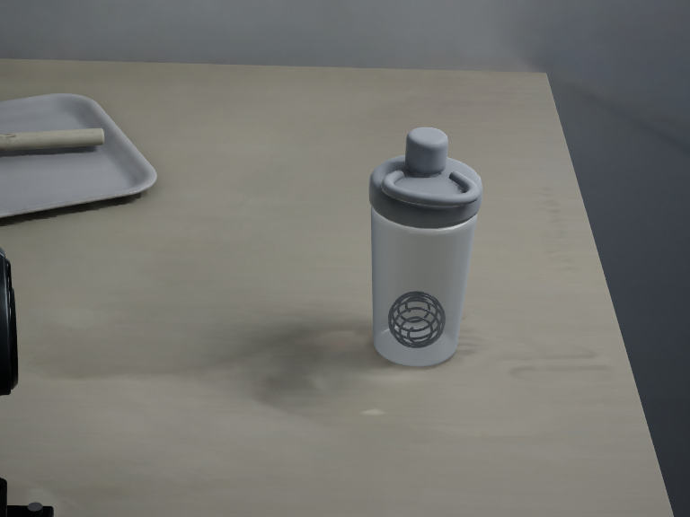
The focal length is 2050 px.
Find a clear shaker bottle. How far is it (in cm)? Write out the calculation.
Location: (420, 329)
Edge pixels: (425, 127), (425, 365)
Size in the image = 365 - 127 = 238 px
Physical size: about 16.4 cm
Distance = focal length * physical size / size in the image = 2050 * 16.4 / 238 = 141.3 cm
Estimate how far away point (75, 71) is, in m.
1.811
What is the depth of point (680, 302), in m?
1.976
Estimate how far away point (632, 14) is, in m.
1.829
